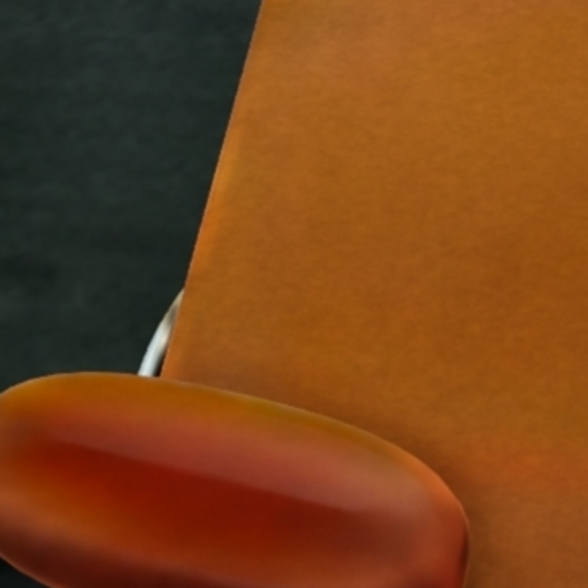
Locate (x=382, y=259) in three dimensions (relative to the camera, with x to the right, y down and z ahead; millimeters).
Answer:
(17, -7, 244)

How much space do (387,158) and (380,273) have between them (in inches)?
1.17

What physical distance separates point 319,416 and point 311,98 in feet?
0.299

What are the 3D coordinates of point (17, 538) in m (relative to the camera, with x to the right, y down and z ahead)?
(-0.044, 0.038, 0.196)

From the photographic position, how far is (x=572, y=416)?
21.9 cm

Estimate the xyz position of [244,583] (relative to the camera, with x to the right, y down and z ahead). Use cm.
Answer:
(-0.7, 4.4, 18.6)

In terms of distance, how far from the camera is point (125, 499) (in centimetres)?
19.4

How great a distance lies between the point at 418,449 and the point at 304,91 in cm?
9.1

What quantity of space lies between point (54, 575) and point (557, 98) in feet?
0.475

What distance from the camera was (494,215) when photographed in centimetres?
24.8

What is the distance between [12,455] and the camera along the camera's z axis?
0.201m

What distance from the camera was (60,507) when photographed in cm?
19.5

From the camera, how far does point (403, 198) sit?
0.827 feet

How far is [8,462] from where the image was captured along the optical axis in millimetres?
200

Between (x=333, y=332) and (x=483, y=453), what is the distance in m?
0.038

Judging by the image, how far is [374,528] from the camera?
18.7cm

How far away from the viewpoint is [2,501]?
19.8 centimetres

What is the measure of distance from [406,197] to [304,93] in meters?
0.037
